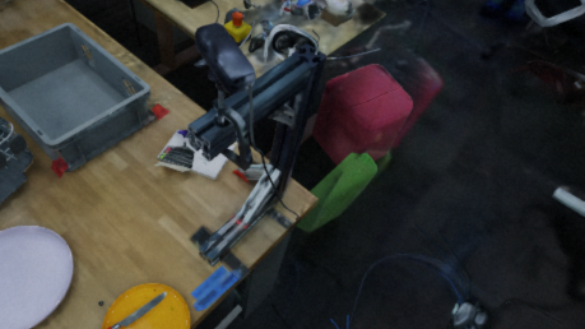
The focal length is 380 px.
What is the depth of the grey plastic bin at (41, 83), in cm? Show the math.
Real size ≈ 40.9 cm
Opposite edges: (23, 40), (118, 142)
Apparent size = √((118 - 23)² + (142 - 40)²) = 139 px
Depth = focal length × real size / apparent size = 380 × 40.9 / 139 = 111.8 cm
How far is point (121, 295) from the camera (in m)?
0.81
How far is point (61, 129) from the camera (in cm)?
105.7
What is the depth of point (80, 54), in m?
1.19
